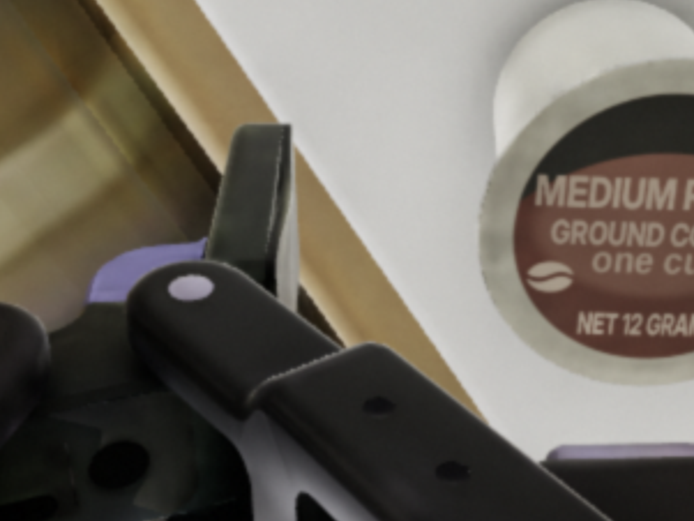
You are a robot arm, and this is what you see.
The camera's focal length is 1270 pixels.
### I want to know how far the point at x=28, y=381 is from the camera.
11 centimeters

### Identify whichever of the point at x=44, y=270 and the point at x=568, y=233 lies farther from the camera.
the point at x=44, y=270

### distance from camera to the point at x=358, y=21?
20 centimeters

